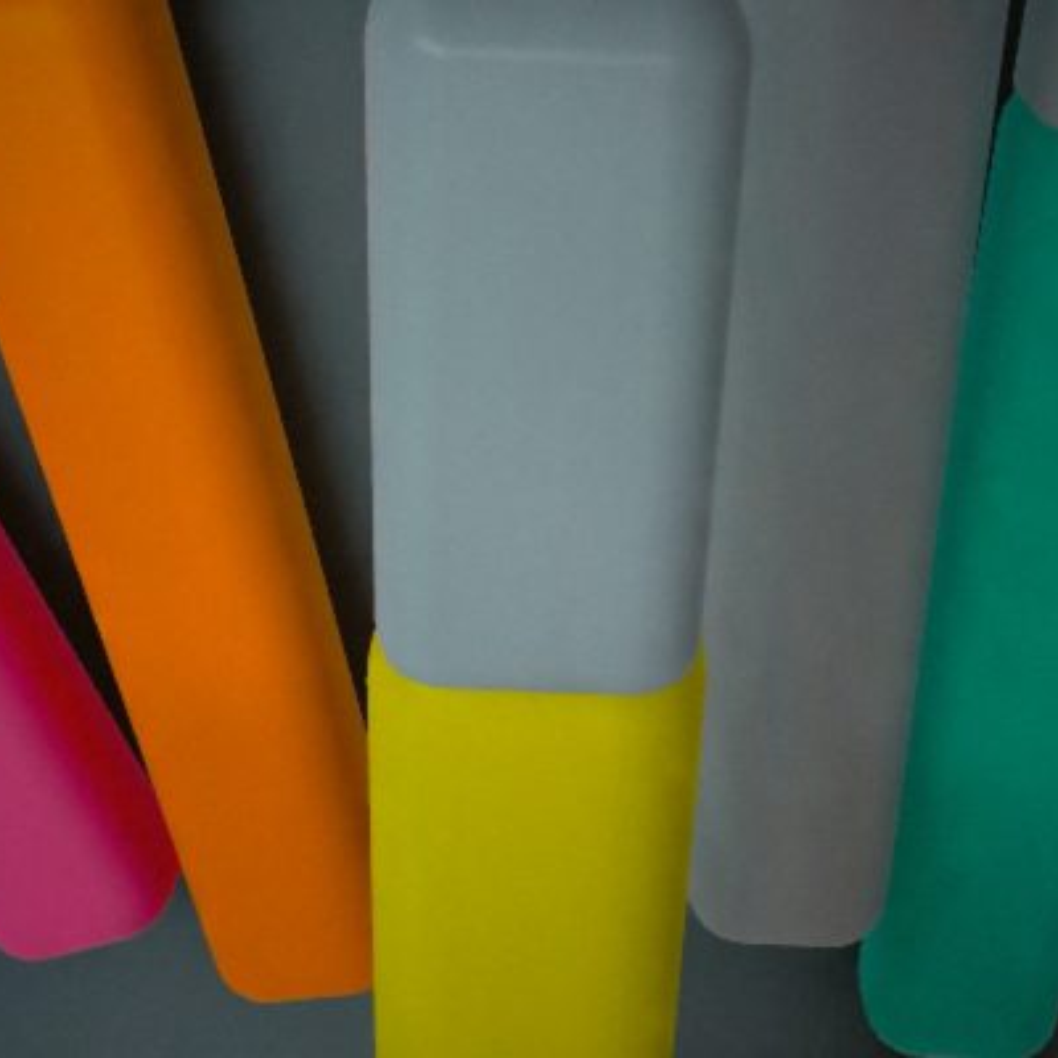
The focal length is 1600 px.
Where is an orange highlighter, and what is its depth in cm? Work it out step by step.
Position in the image: (167, 585)
Endpoints: (61, 522), (288, 446)
Size in pixels = sqrt((288 - 61)**2 + (522 - 446)**2) = 239 px
Real size ~ 1.4 cm
Depth = focal length * real size / size in pixels = 1600 * 1.4 / 239 = 9.4 cm
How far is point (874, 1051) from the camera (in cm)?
13.0
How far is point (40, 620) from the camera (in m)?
0.108
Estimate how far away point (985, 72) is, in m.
0.084
